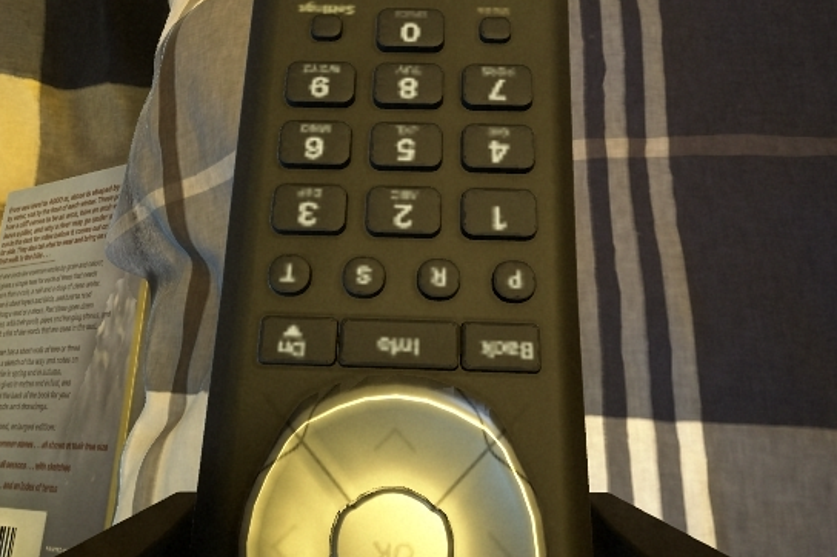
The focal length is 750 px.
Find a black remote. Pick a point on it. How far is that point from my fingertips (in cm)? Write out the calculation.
Where the fingertips would meet: pixel (378, 532), depth ≈ 10.1 cm
Black remote: pixel (379, 377), depth ≈ 9.1 cm
Forward = object depth - fingertip depth = 9.1 - 10.1 = -1.0 cm
Right of the fingertips ≈ 0.0 cm
Down from the fingertips ≈ -2.3 cm
Distance = √(forward² + right² + down²) = √((-1.0)² + 0.0² + (-2.3)²) = 2.5 cm
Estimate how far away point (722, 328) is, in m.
0.185
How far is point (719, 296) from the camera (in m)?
0.190
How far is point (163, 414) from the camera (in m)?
0.251
